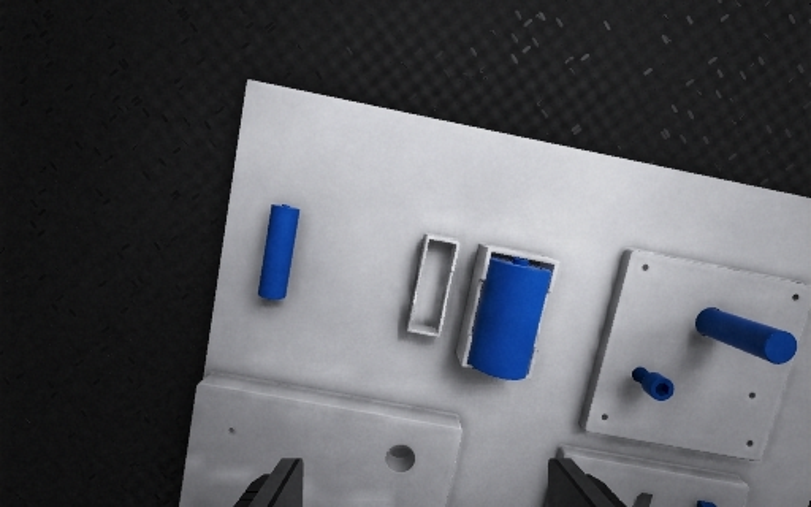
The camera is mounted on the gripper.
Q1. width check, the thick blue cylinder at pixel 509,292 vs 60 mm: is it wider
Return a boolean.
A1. False

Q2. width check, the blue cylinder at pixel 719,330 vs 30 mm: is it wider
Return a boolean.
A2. False

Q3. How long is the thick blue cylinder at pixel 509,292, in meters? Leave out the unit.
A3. 0.062

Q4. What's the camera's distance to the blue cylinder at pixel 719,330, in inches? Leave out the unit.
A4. 8.2

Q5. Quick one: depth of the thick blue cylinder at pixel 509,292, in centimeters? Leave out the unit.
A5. 19.6

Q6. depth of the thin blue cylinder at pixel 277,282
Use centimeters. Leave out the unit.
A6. 21.0

